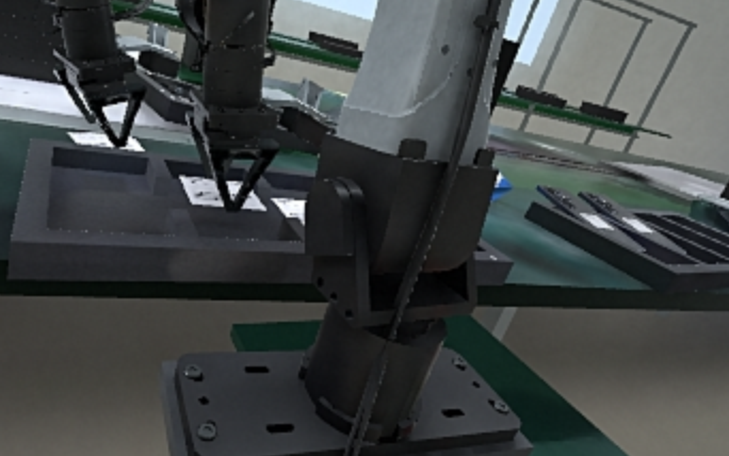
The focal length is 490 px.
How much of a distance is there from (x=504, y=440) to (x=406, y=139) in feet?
0.648

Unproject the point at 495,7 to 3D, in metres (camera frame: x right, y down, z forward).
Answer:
(0.051, -0.097, 0.219)

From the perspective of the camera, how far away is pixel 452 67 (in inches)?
8.85

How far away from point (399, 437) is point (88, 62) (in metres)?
0.471

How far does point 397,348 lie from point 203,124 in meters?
0.277

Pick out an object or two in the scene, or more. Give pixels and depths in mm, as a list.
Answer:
- tray [719, 258]: 922 mm

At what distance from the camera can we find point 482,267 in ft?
1.830

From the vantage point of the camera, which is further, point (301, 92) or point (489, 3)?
point (301, 92)

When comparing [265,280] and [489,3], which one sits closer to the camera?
[489,3]

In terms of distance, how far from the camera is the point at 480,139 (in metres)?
0.252

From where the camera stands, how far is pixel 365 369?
0.826 feet

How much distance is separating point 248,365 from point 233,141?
0.688 ft

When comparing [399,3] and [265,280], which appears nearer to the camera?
[399,3]

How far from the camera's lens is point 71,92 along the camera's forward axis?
1.770 ft

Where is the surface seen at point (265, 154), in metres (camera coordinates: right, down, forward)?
(-0.101, -0.072, 0.446)

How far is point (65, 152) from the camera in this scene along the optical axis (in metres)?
0.451

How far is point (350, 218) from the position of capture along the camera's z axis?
231mm

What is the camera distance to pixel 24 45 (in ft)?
2.140
